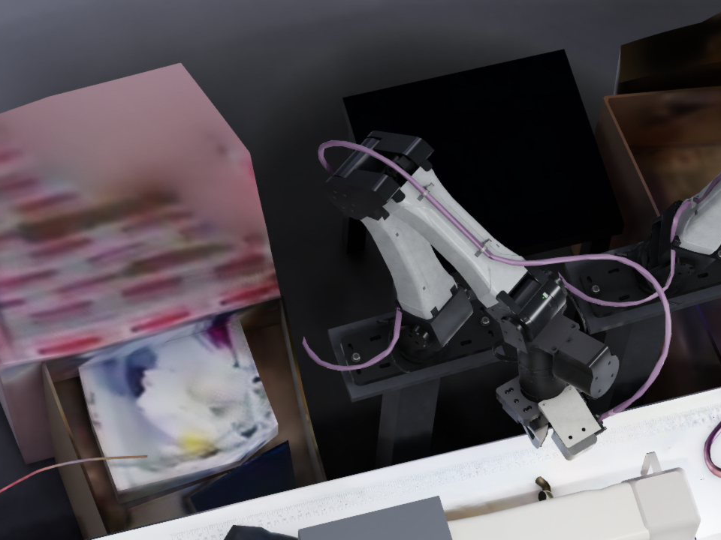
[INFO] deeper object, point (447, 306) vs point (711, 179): point (711, 179)
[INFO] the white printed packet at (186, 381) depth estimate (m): 4.4
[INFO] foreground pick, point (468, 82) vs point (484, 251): point (484, 251)
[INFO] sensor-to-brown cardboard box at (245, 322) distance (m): 4.4
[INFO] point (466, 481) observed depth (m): 3.9
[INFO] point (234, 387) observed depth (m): 4.3
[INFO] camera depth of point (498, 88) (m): 4.5
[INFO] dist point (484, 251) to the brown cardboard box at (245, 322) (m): 0.9
